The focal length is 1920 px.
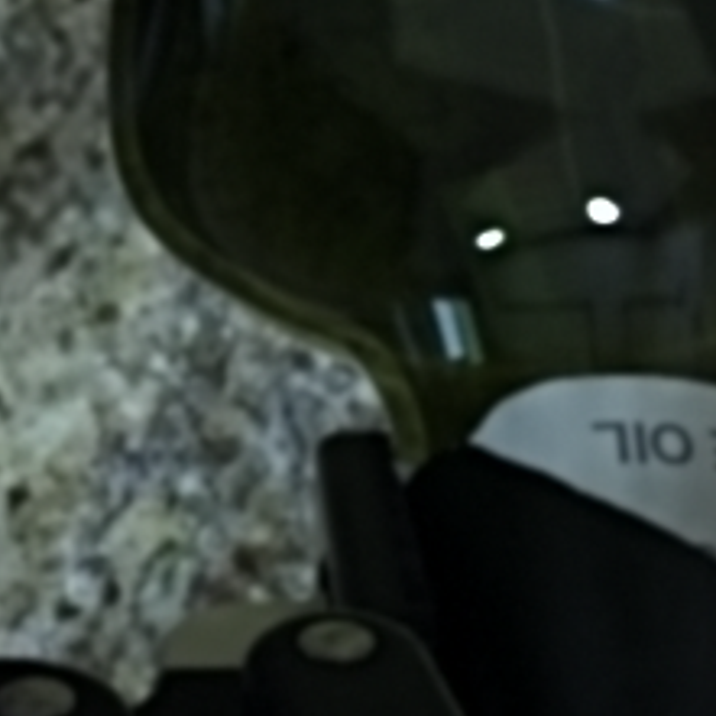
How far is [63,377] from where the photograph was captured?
1.547 ft

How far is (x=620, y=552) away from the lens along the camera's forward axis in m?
0.14

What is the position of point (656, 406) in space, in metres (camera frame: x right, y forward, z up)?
(0.022, 0.146, -0.004)

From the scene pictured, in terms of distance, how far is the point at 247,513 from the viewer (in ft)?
1.50

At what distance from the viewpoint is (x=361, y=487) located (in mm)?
153

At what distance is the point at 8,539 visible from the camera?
45.2 cm

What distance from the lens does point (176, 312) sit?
18.92 inches

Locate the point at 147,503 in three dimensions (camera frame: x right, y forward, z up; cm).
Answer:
(-5.0, 45.8, -3.4)

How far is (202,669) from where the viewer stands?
13.2 cm

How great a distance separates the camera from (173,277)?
0.48 metres

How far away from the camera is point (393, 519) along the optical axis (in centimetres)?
14.7
